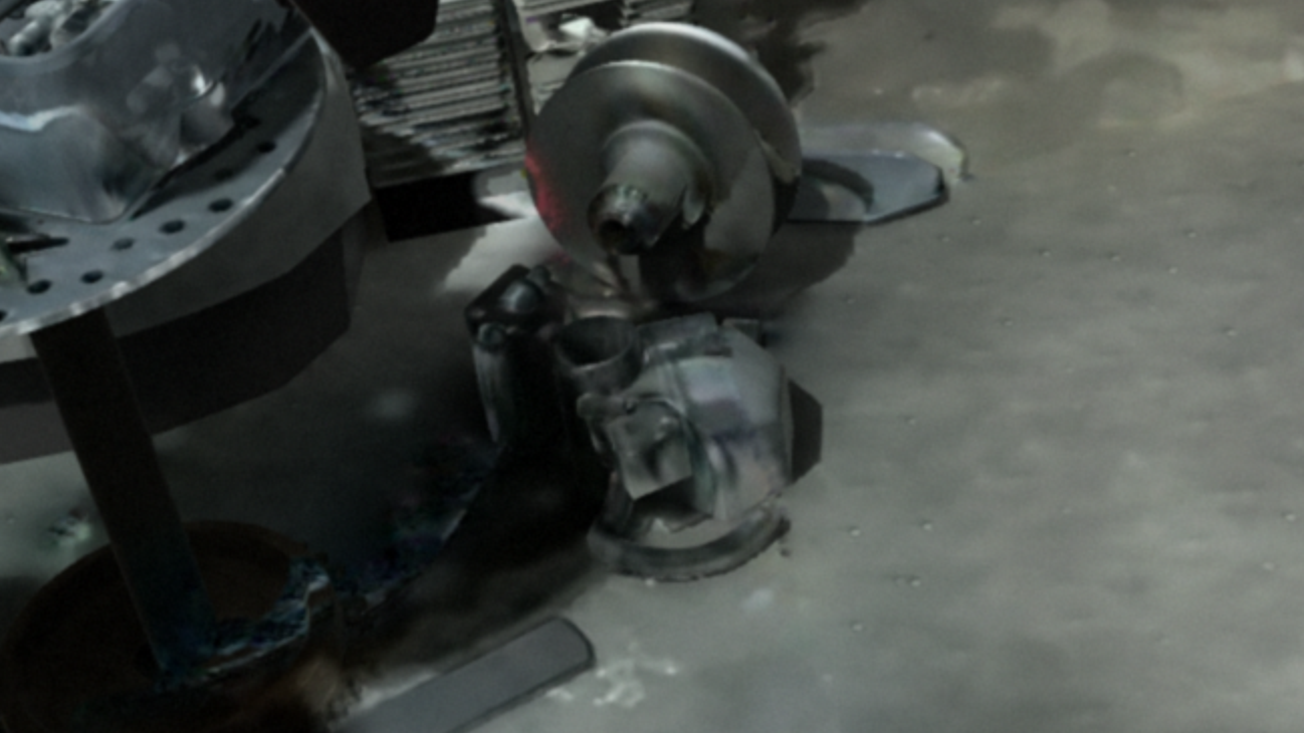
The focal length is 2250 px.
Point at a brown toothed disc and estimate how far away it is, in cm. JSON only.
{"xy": [228, 607], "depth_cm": 89.6}
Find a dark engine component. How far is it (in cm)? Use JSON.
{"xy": [525, 412], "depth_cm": 92.5}
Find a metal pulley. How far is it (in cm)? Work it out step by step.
Pixel: (700, 125)
Opposite edges: (564, 83), (771, 238)
Size in pixels = sqrt((771 - 564)^2 + (238 - 83)^2) = 259 px
Actual size: about 10.9 cm
Distance = focal length * actual size / size in pixels = 2250 * 10.9 / 259 = 94.7 cm
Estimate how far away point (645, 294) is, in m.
1.003
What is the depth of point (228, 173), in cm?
69.3
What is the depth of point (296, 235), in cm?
95.6
